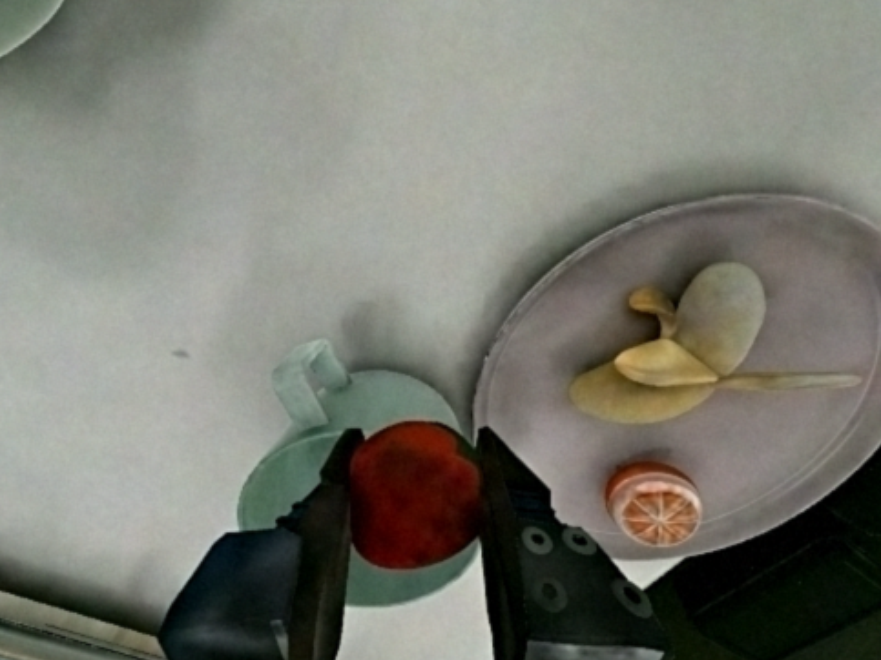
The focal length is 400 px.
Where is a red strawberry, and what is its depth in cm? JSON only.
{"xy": [394, 473], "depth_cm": 10.3}
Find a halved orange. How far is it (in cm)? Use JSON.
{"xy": [637, 502], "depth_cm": 25.6}
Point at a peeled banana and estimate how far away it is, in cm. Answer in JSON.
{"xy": [712, 303], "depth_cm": 20.1}
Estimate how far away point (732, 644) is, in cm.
111.9
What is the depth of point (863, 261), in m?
0.220
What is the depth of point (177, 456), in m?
0.287
